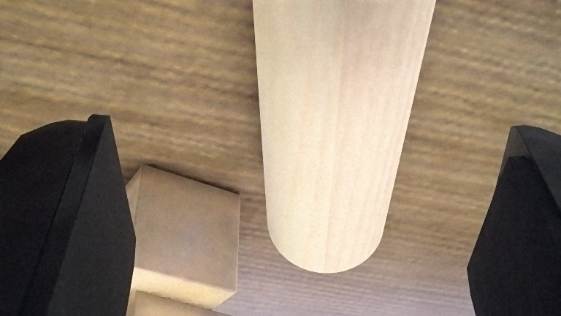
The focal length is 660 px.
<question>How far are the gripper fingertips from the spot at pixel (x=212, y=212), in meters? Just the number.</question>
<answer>0.09</answer>
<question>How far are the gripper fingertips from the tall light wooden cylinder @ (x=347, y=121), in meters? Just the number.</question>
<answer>0.03</answer>
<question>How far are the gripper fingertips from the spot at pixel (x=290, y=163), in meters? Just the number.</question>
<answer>0.04</answer>
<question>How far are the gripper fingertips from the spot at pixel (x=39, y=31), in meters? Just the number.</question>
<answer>0.08</answer>
